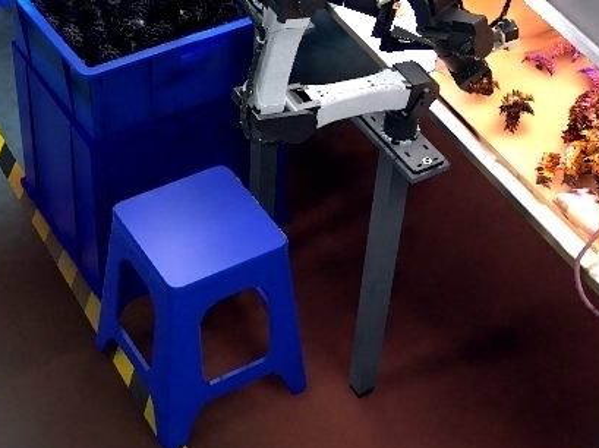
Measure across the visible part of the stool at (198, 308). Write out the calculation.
Actual size ≈ 46.3 cm
Endpoints: (145, 191), (235, 387)
Size in the image = √((235 - 145)² + (387 - 191)²) = 216 px
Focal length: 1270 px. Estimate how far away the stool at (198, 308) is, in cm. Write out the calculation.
Distance = focal length · actual size / size in the image = 1270 · 46.3 / 216 = 272.2 cm
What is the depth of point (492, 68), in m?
2.48
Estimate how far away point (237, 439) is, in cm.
279.1
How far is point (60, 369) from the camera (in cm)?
289.6
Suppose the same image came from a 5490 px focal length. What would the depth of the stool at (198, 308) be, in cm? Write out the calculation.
Distance = focal length · actual size / size in the image = 5490 · 46.3 / 216 = 1176.8 cm
